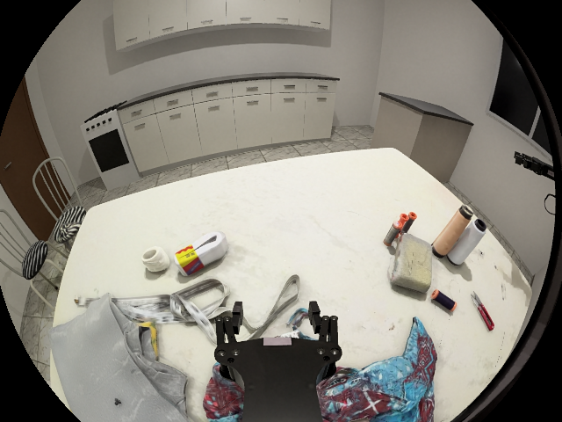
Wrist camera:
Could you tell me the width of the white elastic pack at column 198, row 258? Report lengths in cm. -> 5
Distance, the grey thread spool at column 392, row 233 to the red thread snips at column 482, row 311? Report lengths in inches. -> 11
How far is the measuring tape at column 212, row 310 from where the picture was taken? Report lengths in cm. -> 27
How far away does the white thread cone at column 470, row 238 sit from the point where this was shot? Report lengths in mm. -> 274
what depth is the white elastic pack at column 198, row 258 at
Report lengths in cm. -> 31
